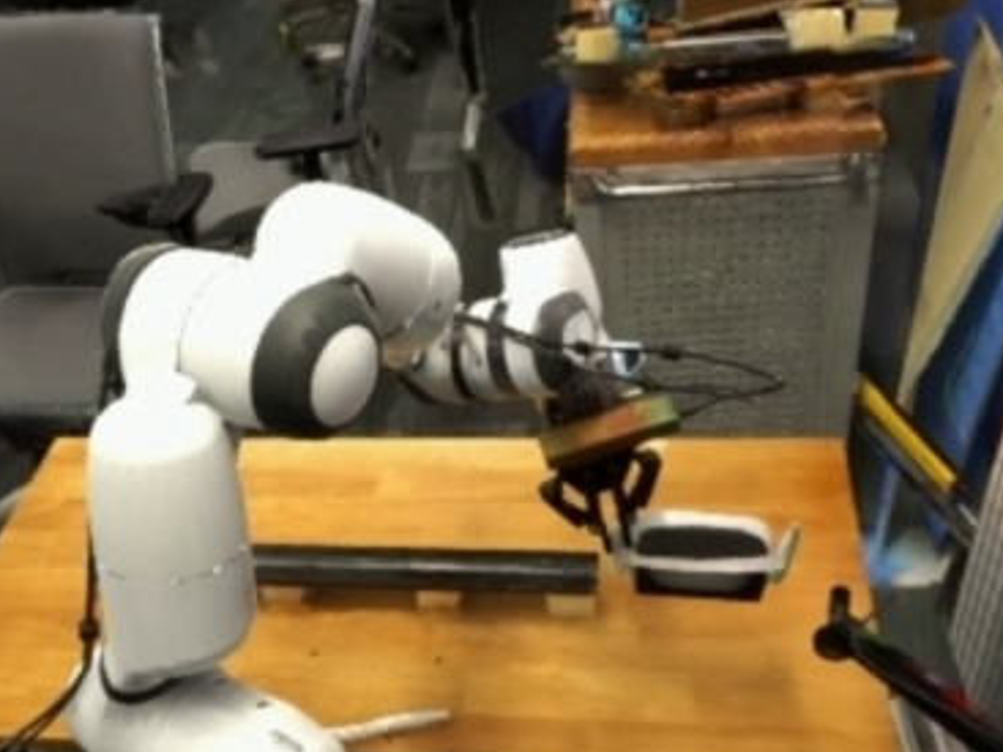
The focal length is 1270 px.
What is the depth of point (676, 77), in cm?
215.4
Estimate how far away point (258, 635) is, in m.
1.636
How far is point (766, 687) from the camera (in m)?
1.468
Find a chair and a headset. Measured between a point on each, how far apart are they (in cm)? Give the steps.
Chair: at (31, 143), depth ≈ 281.0 cm
Headset: at (660, 564), depth ≈ 132.7 cm
Difference in the image plane ≈ 136.1 cm
Depth difference = 281.0 − 132.7 = 148.3 cm
Straight-line distance = √(difference in the image plane² + depth difference²) = √(136.1² + 148.3²) = 201.3 cm
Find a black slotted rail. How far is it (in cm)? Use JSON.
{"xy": [452, 567], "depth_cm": 161.9}
